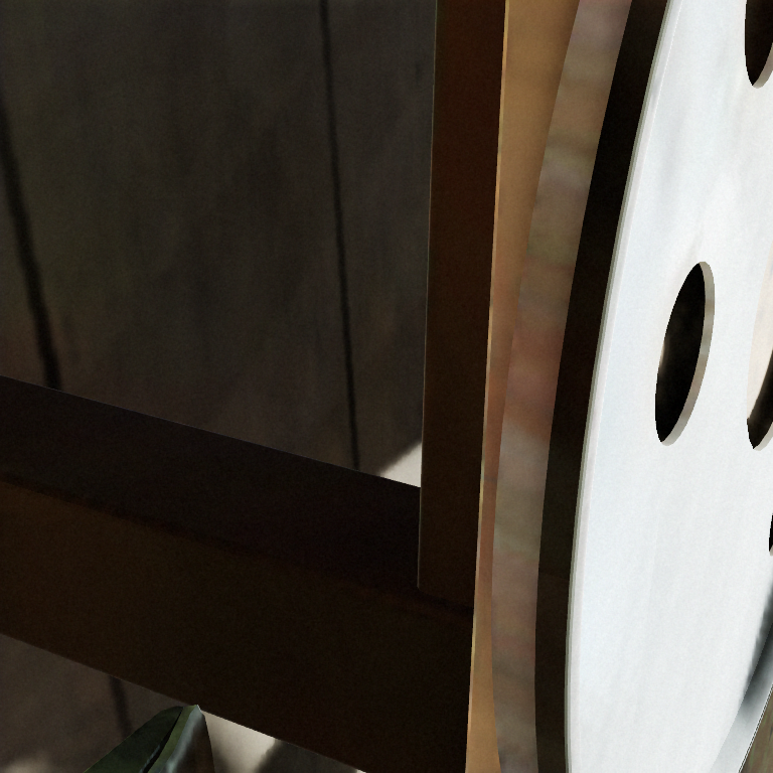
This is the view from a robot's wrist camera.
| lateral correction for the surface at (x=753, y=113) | right 3 cm |
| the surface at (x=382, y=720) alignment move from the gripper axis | left 3 cm, down 11 cm |
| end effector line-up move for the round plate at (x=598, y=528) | right 1 cm, up 1 cm |
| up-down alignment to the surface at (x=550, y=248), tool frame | up 4 cm |
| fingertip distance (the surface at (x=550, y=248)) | 4 cm |
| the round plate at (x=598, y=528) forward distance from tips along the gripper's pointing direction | 2 cm |
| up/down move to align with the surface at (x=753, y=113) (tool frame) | up 4 cm |
